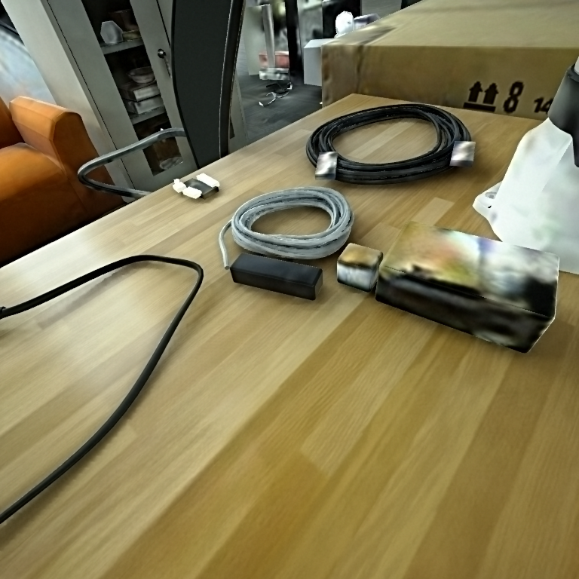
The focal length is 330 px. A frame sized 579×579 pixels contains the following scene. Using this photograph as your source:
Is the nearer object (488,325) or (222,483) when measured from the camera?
(222,483)

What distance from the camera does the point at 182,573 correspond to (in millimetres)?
175

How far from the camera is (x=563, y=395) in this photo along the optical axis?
0.727 ft

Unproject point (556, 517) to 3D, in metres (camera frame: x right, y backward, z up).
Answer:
(0.143, -0.177, -0.122)

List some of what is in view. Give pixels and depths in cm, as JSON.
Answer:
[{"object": "chair", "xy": [199, 34], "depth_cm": 61.7}, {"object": "grey coil", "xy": [240, 228], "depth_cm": 35.3}, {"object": "small cube", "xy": [358, 273], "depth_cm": 29.1}, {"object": "rectangular block", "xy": [500, 301], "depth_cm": 22.7}, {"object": "black coiled cable", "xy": [364, 172], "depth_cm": 42.6}]

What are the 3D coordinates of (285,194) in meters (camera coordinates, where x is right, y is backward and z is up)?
(-0.005, -0.400, 0.116)

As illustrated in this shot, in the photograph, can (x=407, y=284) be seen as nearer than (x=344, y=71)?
Yes

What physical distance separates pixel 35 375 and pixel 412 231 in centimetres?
34.1

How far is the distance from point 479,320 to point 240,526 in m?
0.21

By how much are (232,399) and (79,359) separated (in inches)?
5.66

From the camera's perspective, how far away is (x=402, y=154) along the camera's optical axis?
1.625 feet

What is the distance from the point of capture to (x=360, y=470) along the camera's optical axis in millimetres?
201

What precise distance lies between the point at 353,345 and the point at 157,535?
177mm

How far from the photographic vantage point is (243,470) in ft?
0.68

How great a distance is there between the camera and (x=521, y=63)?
545 mm

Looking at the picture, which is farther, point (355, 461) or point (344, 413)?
point (344, 413)

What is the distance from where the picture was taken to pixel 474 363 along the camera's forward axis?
0.800ft

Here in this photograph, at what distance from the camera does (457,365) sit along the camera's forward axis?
9.62 inches
